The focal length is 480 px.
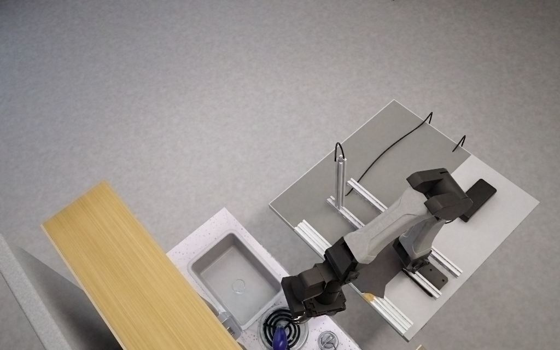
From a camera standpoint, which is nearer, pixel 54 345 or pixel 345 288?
pixel 54 345

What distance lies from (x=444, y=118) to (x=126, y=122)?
160.4 centimetres

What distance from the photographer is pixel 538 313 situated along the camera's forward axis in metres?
1.837

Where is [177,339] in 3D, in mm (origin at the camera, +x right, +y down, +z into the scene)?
(-184, 295, 867)

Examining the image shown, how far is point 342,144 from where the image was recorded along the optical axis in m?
1.522

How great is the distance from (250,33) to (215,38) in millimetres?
202

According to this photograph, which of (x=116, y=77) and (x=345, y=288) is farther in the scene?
(x=116, y=77)

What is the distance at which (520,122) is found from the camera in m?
2.280

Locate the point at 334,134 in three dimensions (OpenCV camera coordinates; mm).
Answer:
(267, -198, 2343)

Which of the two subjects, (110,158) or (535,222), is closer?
(535,222)

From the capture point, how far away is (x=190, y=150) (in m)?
2.374

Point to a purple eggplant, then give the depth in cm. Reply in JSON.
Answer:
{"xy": [279, 336], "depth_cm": 123.6}

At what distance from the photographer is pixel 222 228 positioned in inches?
57.87

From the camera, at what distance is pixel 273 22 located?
9.119 feet

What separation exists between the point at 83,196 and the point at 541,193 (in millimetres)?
1874

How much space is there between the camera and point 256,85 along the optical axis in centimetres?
255.0

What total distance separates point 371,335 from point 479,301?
1.468 feet

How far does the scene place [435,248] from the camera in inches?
51.19
